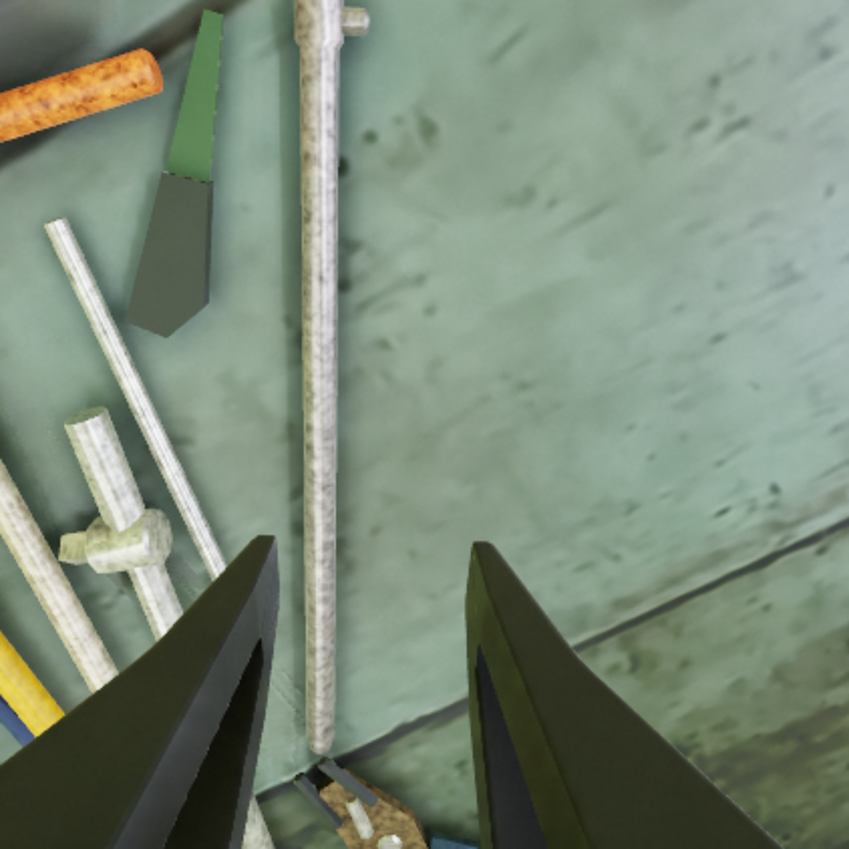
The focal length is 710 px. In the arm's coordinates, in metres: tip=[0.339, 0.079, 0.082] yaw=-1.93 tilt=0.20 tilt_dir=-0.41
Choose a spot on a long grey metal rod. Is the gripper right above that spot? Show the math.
Long grey metal rod: pixel (324, 37)
Spot straight below the gripper: (381, 345)
Error right in the image ≈ -0.017 m
Error up in the image ≈ 0.086 m
Image right, in the arm's axes = (cos(yaw), sin(yaw)) = (cos(-1.93), sin(-1.93)) = (-0.352, -0.936)
Image up, in the arm's axes = (-sin(yaw), cos(yaw)) = (0.936, -0.352)
Move = error right * image right + error up * image up = -0.017 * (-0.352, -0.936) + 0.086 * (0.936, -0.352) = (0.086, -0.014) m
Goal = tip + move = (0.339, 0.079) + (0.086, -0.014) = (0.425, 0.065) m
Length of the move = sqrt(0.086^2 + (-0.014)^2) = 0.087 m
Lined up (within 0.02 m)? 0.087 >= 0.02, so no
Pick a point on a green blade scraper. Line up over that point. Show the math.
Green blade scraper: pixel (174, 262)
Spot straight below the gripper: (381, 345)
Error right in the image ≈ -0.061 m
Error up in the image ≈ 0.025 m
Image right, in the arm's axes = (cos(yaw), sin(yaw)) = (cos(-1.93), sin(-1.93)) = (-0.352, -0.936)
Image up, in the arm's axes = (-sin(yaw), cos(yaw)) = (0.936, -0.352)
Move = error right * image right + error up * image up = -0.061 * (-0.352, -0.936) + 0.025 * (0.936, -0.352) = (0.045, 0.048) m
Goal = tip + move = (0.339, 0.079) + (0.045, 0.048) = (0.384, 0.127) m
Length of the move = sqrt(0.045^2 + 0.048^2) = 0.066 m
Lined up before moving (within 0.02 m)? 0.066 >= 0.02, so no
